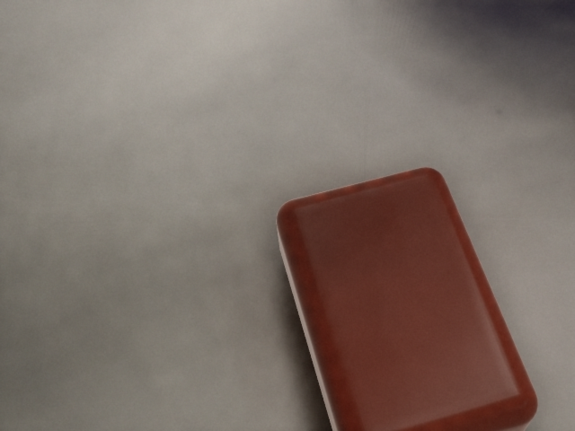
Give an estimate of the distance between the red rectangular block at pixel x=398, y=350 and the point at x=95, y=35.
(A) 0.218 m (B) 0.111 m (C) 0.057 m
A
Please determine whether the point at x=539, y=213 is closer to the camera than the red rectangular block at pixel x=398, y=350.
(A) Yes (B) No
B
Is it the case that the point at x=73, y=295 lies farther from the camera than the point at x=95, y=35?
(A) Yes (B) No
B
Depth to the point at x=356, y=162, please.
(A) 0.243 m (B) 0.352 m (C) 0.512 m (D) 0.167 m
B
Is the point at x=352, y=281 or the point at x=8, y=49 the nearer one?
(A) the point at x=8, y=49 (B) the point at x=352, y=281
B
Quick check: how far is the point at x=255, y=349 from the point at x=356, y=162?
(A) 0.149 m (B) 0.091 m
B
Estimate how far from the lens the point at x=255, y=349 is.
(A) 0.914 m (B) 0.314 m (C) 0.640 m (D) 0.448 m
B
